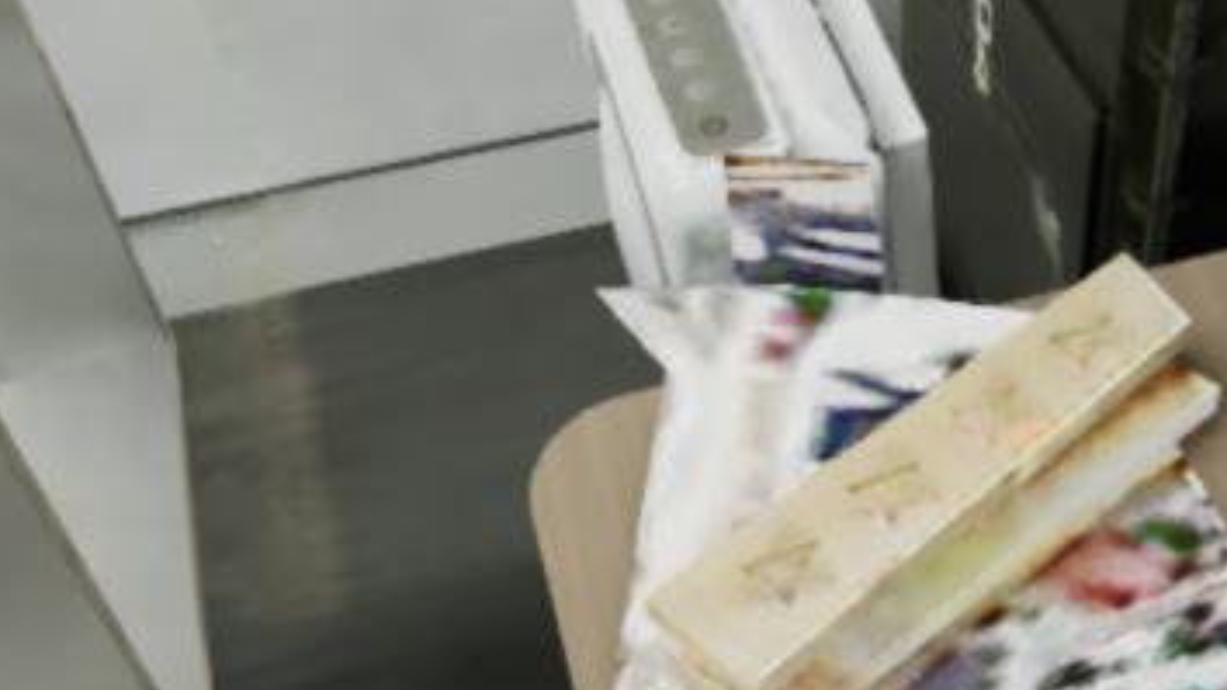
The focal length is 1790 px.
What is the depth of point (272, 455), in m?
1.551
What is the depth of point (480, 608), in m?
1.440
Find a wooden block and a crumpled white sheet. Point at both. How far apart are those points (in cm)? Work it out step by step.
Wooden block: pixel (899, 501), depth ≈ 57.4 cm
Crumpled white sheet: pixel (1062, 663), depth ≈ 57.9 cm
Gap across the image ≈ 7.5 cm
Depth gap = 57.9 − 57.4 = 0.5 cm
Straight-line distance = √(gap across the image² + depth gap²) = √(7.5² + 0.5²) = 7.5 cm
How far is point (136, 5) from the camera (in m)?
1.592
